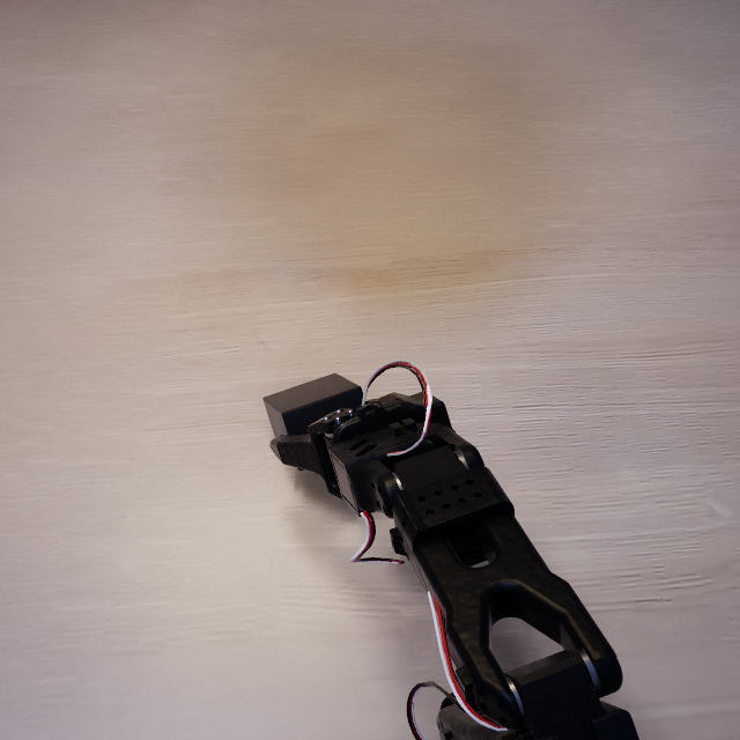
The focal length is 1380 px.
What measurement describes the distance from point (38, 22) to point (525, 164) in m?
0.38

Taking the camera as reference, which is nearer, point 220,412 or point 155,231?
point 220,412

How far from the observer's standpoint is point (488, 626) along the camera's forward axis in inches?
23.82

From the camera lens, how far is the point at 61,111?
1013 mm

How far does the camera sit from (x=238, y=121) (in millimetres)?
1014

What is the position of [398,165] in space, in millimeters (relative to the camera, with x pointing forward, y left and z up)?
(1002, -21, 148)

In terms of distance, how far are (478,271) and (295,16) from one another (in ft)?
0.85

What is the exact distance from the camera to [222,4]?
106.3 centimetres

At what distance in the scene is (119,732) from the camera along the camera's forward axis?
0.82 meters

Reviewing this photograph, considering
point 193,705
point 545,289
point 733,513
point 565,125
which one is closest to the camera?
point 193,705

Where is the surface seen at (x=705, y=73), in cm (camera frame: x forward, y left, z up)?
(105.1, -25.5, 22.5)

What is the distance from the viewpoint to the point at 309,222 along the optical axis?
0.98 meters

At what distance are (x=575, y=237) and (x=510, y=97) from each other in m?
0.13

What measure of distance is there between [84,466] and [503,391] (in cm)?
27.9

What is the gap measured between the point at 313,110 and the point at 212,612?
0.39 meters

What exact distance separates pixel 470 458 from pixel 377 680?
0.22 metres

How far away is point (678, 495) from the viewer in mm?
896

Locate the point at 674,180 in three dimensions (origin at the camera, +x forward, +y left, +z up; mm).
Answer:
(1005, -221, 137)

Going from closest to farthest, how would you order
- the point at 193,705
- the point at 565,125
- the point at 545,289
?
the point at 193,705
the point at 545,289
the point at 565,125

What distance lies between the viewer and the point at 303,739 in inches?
32.19

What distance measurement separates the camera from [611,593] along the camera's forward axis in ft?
2.84

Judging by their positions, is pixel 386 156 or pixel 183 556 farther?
pixel 386 156
